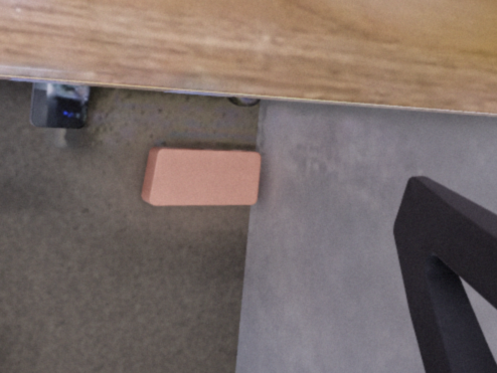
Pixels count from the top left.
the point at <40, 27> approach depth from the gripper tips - 0.140 m
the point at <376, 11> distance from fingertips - 0.211 m
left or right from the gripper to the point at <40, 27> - left
